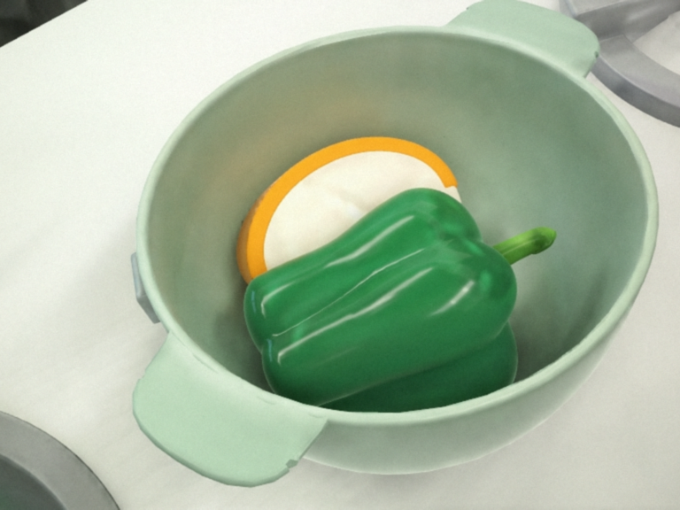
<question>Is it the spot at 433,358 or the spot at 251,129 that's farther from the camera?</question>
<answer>The spot at 251,129.</answer>
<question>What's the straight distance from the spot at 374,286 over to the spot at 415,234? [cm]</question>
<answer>Around 1.5 cm.</answer>
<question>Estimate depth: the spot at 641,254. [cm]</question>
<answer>Around 23.1 cm.</answer>
